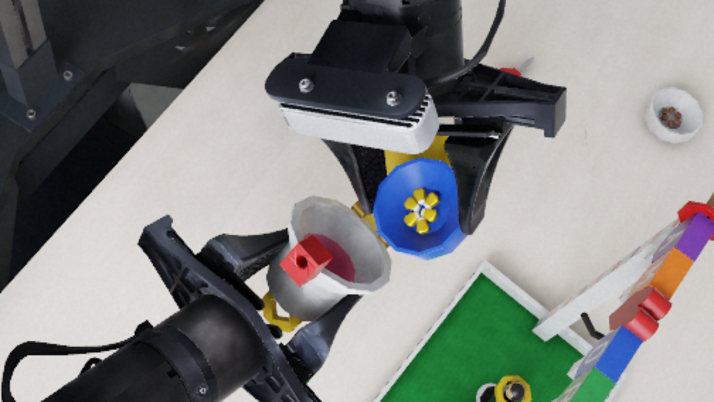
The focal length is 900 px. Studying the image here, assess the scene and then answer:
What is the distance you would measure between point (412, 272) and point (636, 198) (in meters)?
0.25

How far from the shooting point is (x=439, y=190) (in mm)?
540

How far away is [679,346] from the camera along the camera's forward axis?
0.86 m

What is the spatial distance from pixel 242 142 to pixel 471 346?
0.28m

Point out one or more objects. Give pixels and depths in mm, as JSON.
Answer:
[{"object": "white dish", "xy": [659, 99], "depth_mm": 955}, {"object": "blue dish", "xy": [397, 187], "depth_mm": 543}]

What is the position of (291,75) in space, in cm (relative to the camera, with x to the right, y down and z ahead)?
(-3.1, -5.9, 42.2)

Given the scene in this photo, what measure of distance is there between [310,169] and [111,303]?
0.733ft

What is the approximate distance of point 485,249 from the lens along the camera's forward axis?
33.81 inches

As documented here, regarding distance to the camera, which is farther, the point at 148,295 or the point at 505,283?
the point at 505,283

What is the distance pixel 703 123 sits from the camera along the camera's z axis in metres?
0.97

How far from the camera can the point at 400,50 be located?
1.364 ft

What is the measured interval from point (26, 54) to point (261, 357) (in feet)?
1.25

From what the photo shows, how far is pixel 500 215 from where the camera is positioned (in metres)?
0.88

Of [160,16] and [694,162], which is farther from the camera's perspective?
[694,162]

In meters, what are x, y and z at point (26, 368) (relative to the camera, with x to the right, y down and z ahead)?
(-0.271, 0.138, 0.732)

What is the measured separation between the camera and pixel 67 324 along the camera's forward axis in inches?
29.65

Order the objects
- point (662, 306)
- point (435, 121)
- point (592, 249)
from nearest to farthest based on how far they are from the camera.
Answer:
point (435, 121), point (662, 306), point (592, 249)

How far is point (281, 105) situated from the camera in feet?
1.37
